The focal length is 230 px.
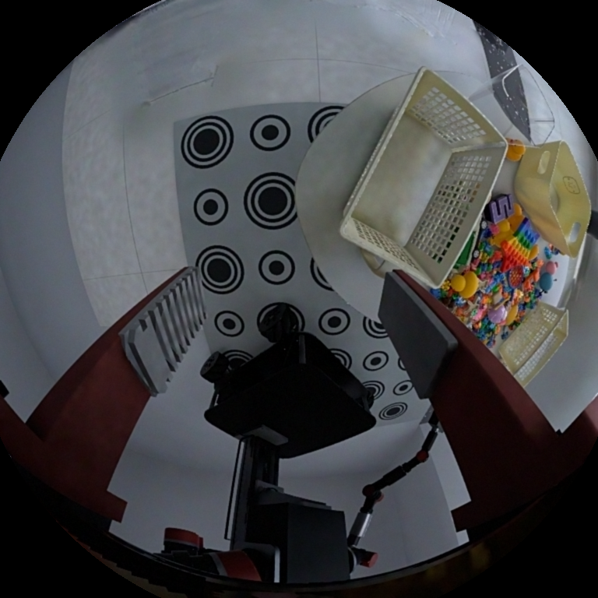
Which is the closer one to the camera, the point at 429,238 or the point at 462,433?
the point at 462,433

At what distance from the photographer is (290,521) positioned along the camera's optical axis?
37.5 centimetres

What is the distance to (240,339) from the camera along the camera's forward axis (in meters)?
1.00

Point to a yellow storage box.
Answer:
(534, 202)

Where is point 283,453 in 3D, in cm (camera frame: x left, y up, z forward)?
(7.8, -79.0, 97.2)

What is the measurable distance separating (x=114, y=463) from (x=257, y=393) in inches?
30.52

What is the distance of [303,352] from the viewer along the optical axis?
73.7 cm

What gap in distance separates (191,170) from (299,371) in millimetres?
792

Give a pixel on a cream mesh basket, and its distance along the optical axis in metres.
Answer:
(412, 145), 0.255 metres

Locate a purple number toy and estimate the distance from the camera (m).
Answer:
(503, 202), 0.257 m

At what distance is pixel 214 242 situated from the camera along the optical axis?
79.7cm

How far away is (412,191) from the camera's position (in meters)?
0.29

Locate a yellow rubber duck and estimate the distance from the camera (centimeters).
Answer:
[462,285], 33.1 centimeters

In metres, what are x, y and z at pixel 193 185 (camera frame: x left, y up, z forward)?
(0.384, 0.412, 0.694)

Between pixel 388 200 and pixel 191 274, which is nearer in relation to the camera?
pixel 191 274

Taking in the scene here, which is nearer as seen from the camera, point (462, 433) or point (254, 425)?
point (462, 433)

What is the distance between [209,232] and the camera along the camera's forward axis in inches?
30.65

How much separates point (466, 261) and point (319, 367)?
720 mm

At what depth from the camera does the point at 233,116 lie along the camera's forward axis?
1.910ft

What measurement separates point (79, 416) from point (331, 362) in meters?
0.92

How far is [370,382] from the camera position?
1.15 meters
